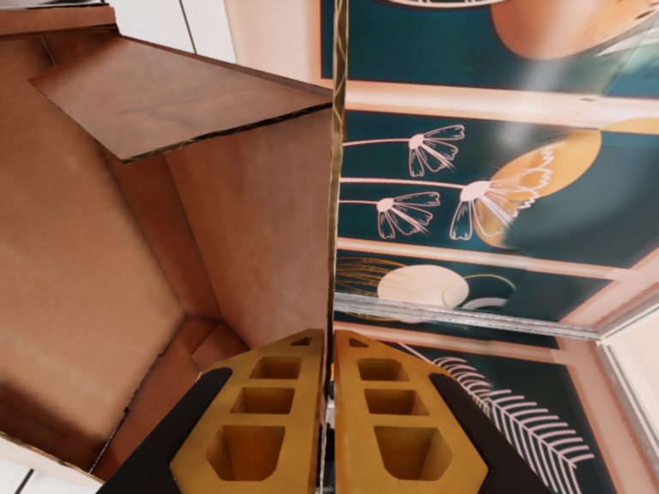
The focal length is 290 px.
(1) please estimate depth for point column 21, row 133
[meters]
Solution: Roughly 0.157 m.
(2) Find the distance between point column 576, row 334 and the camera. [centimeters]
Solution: Maybe 81.8 cm.
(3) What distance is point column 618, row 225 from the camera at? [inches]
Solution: I'd estimate 22.2 in.
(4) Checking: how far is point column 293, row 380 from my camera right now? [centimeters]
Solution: Somewhere near 6.0 cm.
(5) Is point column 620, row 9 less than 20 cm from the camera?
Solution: no
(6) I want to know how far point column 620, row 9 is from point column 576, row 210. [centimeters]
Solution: Straight line: 32.9 cm.
